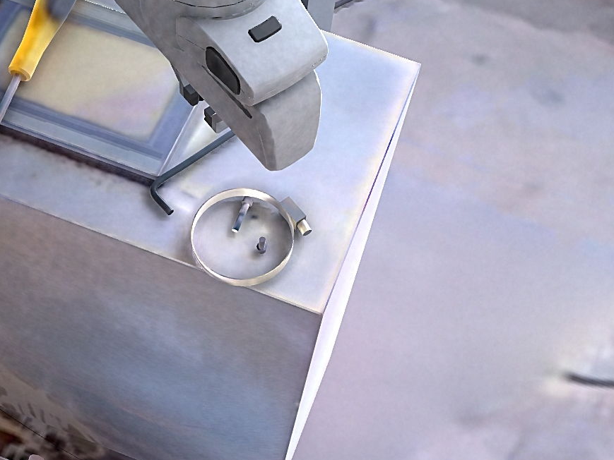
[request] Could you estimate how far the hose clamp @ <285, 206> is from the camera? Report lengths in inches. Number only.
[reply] 29.8
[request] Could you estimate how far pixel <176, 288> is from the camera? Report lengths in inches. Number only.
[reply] 31.1
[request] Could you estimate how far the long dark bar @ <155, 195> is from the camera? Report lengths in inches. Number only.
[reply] 29.9
